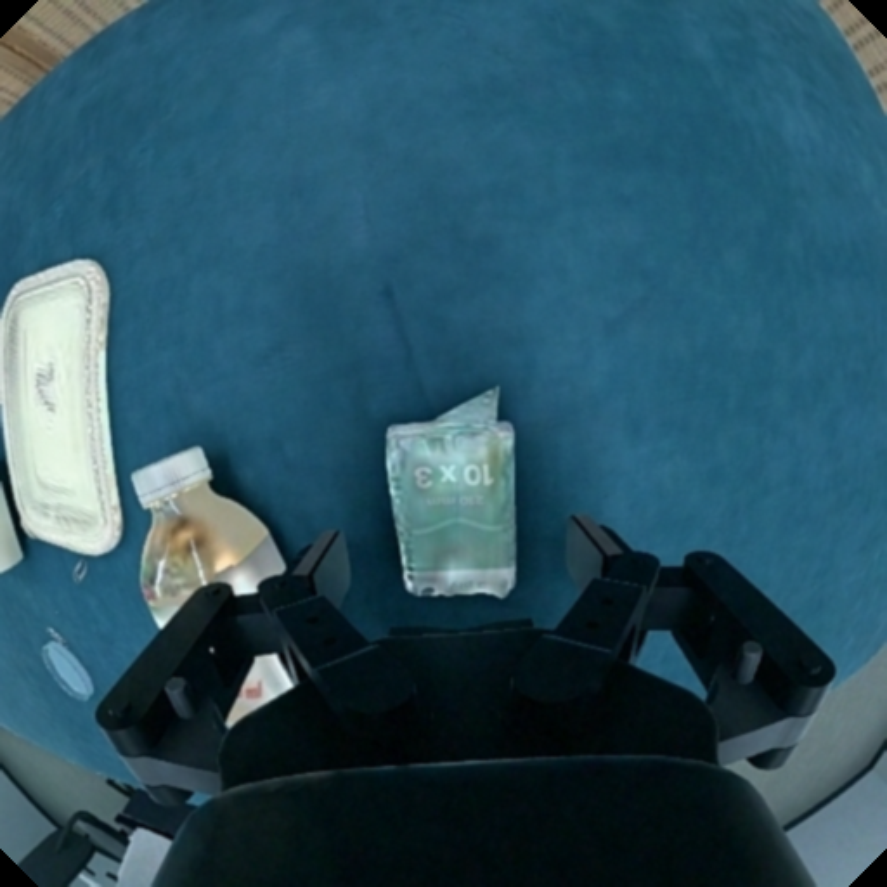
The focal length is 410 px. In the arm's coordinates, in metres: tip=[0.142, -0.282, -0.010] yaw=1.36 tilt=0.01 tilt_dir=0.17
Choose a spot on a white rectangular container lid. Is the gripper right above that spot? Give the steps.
White rectangular container lid: pixel (56, 369)
Going straight down, the gripper lands at: (455, 527)
Error right in the picture: about -0.236 m
Error up in the picture: about 0.094 m
Picture right, in the arm's axes = (cos(yaw), sin(yaw)) = (cos(1.36), sin(1.36)) = (0.209, 0.978)
Picture up, in the arm's axes = (-sin(yaw), cos(yaw)) = (-0.978, 0.209)
Move = error right * picture right + error up * picture up = -0.236 * (0.209, 0.978) + 0.094 * (-0.978, 0.209) = (-0.141, -0.211) m
New position = tip + move = (0.142, -0.282) + (-0.141, -0.211) = (0.001, -0.493) m
Distance to move = sqrt((-0.141)^2 + (-0.211)^2) = 0.254 m
Lined up (within 0.02 m)? 0.254 >= 0.02, so no
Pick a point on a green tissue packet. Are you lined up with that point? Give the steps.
Green tissue packet: pixel (466, 532)
Going straight down, the gripper lands at: (455, 527)
Error right in the picture: about 0.004 m
Error up in the picture: about -0.002 m
Picture right, in the arm's axes = (cos(yaw), sin(yaw)) = (cos(1.36), sin(1.36)) = (0.209, 0.978)
Picture up, in the arm's axes = (-sin(yaw), cos(yaw)) = (-0.978, 0.209)
Move = error right * picture right + error up * picture up = 0.004 * (0.209, 0.978) + (-0.002) * (-0.978, 0.209) = (0.003, 0.003) m
New position = tip + move = (0.142, -0.282) + (0.003, 0.003) = (0.145, -0.279) m
Distance to move = sqrt(0.003^2 + 0.003^2) = 0.004 m
Lined up (within 0.02 m)? 0.004 < 0.02, so yes
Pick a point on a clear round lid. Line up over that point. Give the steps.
Clear round lid: pixel (54, 657)
Going straight down, the gripper lands at: (455, 527)
Error right in the picture: about -0.368 m
Error up in the picture: about -0.140 m
Picture right, in the arm's axes = (cos(yaw), sin(yaw)) = (cos(1.36), sin(1.36)) = (0.209, 0.978)
Picture up, in the arm's axes = (-sin(yaw), cos(yaw)) = (-0.978, 0.209)
Move = error right * picture right + error up * picture up = -0.368 * (0.209, 0.978) + (-0.140) * (-0.978, 0.209) = (0.060, -0.389) m
New position = tip + move = (0.142, -0.282) + (0.060, -0.389) = (0.202, -0.671) m
Distance to move = sqrt(0.060^2 + (-0.389)^2) = 0.394 m
Already lined up (within 0.02 m)? 0.394 >= 0.02, so no
